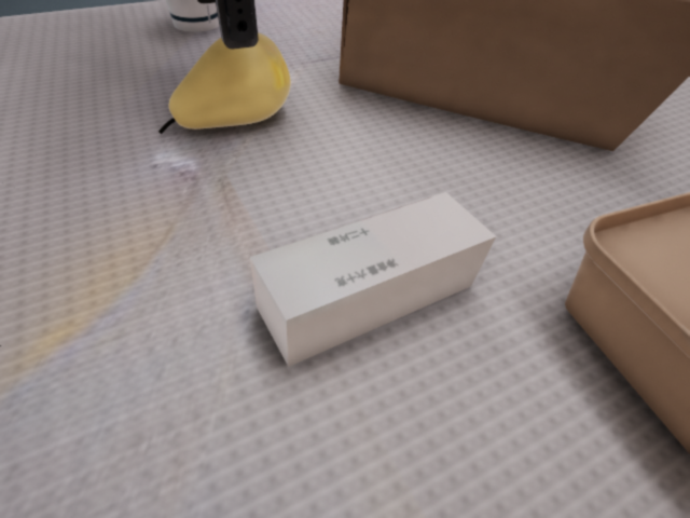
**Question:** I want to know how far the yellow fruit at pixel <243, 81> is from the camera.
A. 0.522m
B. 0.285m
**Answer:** B

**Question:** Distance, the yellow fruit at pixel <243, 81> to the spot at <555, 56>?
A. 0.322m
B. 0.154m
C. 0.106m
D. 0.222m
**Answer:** D

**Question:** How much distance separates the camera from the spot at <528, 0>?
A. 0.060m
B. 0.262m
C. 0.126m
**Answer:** B

